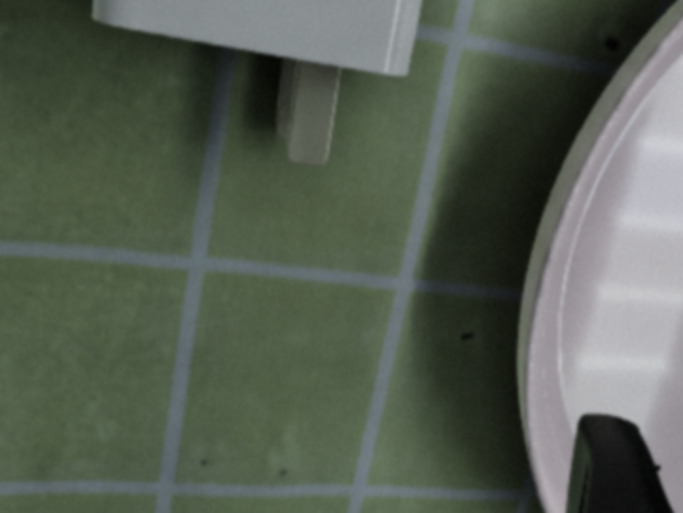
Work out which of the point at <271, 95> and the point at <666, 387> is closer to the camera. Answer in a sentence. It's the point at <271, 95>.
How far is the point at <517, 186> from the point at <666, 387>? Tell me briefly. Close to 2.4 inches.
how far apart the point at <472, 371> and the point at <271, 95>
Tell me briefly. ~2.8 inches
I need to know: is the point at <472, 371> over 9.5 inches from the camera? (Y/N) N
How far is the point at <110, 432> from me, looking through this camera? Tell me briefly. 6.5 inches, roughly.
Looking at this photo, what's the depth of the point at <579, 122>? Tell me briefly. About 6.3 inches.
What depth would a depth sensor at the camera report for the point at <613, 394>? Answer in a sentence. The camera is 7.1 inches from the point at <613, 394>.
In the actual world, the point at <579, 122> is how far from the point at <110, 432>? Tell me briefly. Best guess: 4.2 inches.
